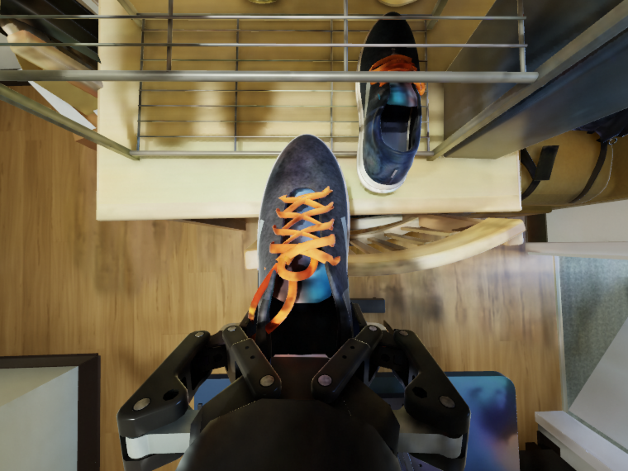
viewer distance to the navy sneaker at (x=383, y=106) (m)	0.32
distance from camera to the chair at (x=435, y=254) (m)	0.34
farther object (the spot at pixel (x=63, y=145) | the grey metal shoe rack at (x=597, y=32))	spot at pixel (x=63, y=145)
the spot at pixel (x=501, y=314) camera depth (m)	1.19
